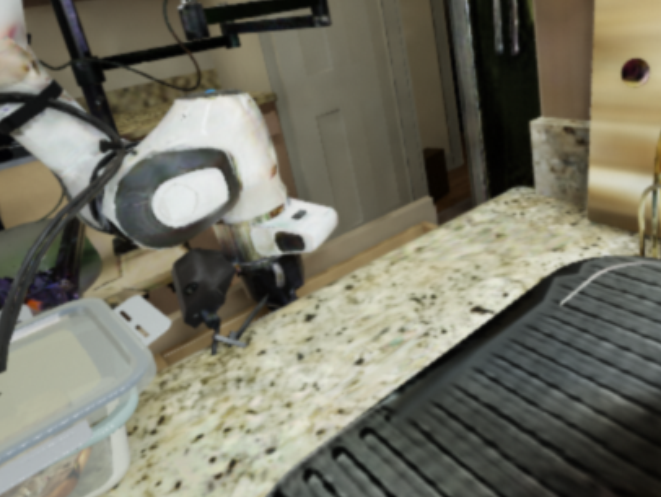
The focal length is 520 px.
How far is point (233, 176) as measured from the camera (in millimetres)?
511

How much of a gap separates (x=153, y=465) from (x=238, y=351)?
0.386 ft

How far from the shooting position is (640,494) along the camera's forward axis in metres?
0.181

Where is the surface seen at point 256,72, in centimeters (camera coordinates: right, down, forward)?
(-30.5, -74.7, 215.1)

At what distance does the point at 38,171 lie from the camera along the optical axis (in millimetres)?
1556

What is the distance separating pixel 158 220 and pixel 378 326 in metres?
0.212

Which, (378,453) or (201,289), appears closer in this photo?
(378,453)

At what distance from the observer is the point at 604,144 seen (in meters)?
0.498

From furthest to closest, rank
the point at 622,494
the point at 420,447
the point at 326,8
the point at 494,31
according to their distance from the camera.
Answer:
the point at 326,8
the point at 494,31
the point at 420,447
the point at 622,494

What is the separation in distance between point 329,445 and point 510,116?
1.867 feet

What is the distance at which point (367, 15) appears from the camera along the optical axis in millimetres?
2196

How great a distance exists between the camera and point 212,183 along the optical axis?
1.607 feet

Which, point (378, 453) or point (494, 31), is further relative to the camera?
point (494, 31)

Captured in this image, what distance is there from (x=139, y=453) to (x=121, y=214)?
18.8 cm

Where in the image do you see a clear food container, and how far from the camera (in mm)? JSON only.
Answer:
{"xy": [96, 356], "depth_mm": 408}

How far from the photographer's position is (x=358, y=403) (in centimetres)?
39.2

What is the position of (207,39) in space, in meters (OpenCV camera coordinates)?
(-0.209, -0.362, 0.883)

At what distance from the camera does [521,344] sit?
0.858 feet
